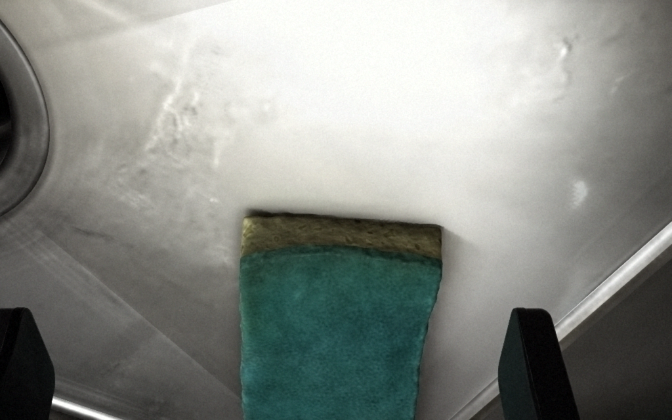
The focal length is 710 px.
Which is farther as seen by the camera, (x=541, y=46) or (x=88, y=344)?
(x=88, y=344)

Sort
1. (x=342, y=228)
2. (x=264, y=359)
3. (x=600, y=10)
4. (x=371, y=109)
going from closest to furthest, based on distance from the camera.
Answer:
1. (x=600, y=10)
2. (x=371, y=109)
3. (x=342, y=228)
4. (x=264, y=359)

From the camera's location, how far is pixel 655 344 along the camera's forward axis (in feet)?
0.788

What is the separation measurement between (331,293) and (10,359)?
0.144 m

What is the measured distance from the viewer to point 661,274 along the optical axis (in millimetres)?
250

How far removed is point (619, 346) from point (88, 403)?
0.733ft

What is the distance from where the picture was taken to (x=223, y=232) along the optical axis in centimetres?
26.2

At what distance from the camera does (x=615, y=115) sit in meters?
0.226

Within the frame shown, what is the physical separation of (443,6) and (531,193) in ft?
0.245

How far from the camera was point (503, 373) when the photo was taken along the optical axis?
0.444 ft

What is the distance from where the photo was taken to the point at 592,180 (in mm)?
240

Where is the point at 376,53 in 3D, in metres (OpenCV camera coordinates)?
(0.012, -0.048, 0.217)

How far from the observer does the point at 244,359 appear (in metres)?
0.273

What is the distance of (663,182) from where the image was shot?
9.43 inches

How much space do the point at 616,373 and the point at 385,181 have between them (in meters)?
0.106

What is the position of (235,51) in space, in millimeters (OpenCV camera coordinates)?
(-31, -49, 219)

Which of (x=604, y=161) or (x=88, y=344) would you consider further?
(x=88, y=344)
